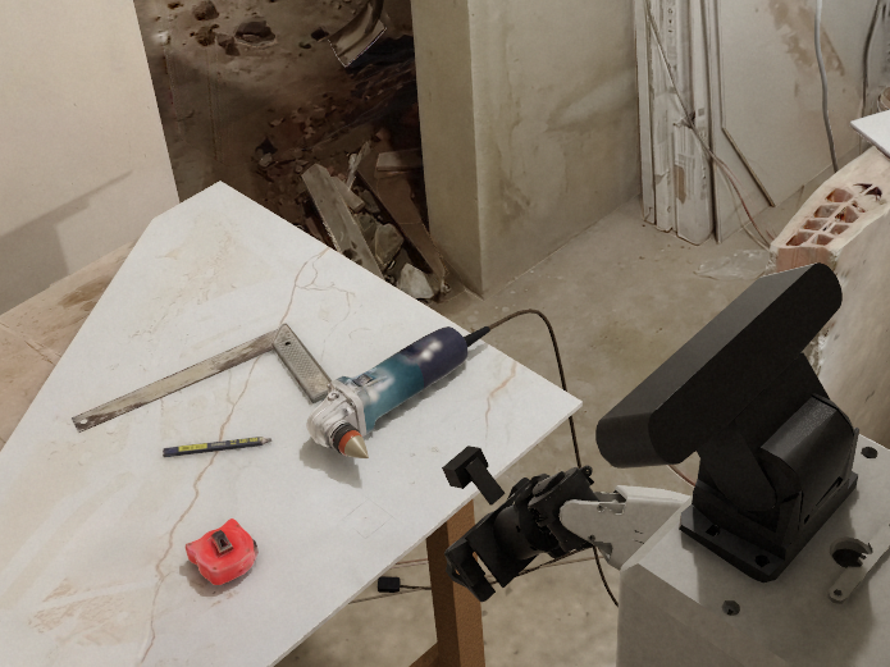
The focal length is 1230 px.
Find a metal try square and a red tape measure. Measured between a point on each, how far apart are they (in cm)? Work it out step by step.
Metal try square: pixel (302, 370), depth ≈ 178.7 cm
Red tape measure: pixel (223, 565), depth ≈ 149.6 cm
Offset in the image plane ≈ 22.0 cm
Depth offset = 178.7 − 149.6 = 29.1 cm
Total distance = √(offset in the image plane² + depth offset²) = √(22.0² + 29.1²) = 36.5 cm
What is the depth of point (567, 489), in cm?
119.0
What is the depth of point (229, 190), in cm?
217.6
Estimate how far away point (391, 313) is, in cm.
188.7
